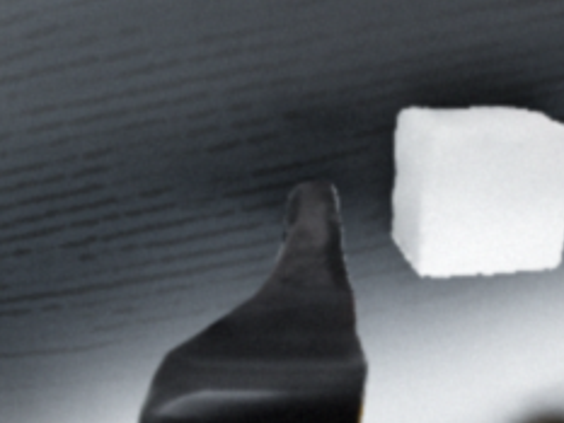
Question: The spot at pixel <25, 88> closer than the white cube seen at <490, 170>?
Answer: Nope.

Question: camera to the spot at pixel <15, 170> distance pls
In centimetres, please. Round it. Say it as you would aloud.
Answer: Thirteen centimetres.

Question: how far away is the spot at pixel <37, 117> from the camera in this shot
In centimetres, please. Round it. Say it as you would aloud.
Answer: Thirteen centimetres.

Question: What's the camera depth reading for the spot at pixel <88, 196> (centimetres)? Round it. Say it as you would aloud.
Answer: Thirteen centimetres.

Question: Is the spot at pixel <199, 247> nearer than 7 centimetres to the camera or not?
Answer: Nope.

